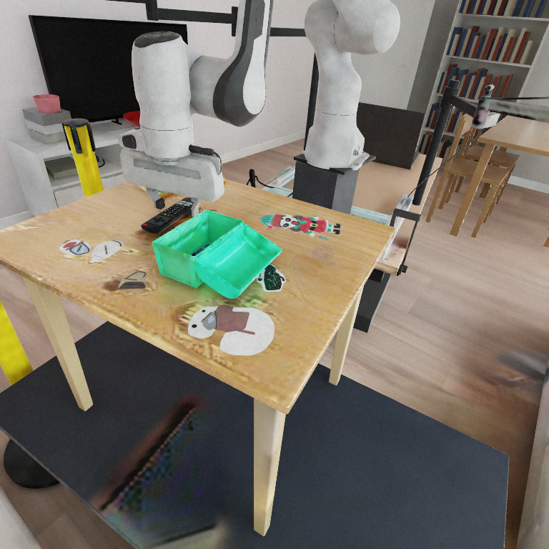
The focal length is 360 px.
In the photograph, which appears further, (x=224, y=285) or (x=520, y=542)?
(x=520, y=542)

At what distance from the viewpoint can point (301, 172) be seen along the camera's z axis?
107.0cm

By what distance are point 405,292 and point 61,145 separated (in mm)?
2251

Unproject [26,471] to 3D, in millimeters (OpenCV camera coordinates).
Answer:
(-808, 643, 1188)

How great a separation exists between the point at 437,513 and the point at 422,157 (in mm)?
1639

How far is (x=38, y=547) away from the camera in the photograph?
0.72m

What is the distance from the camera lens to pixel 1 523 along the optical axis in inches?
28.75

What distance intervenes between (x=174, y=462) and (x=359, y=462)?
16.56 inches

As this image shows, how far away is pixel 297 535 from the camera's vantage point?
0.72 m

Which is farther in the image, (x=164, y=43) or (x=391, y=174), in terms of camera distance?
(x=391, y=174)

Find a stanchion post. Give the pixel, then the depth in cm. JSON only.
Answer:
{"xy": [83, 157], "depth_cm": 114.1}

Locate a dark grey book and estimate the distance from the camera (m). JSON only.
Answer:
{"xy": [42, 119], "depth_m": 2.100}

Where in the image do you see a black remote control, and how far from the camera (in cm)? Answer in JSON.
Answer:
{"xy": [167, 216], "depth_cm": 69.5}

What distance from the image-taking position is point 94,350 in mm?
1060

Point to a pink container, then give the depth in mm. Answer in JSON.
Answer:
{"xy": [41, 102], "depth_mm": 2096}

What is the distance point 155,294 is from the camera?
53.2 centimetres

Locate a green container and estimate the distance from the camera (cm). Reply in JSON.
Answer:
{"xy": [237, 264], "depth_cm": 57.6}

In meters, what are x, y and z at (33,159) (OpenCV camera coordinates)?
(-1.374, -0.656, 2.080)

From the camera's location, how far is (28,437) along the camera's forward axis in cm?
84.1

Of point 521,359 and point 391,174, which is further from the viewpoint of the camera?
point 521,359

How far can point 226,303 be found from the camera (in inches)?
20.77

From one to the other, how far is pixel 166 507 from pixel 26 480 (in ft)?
2.44
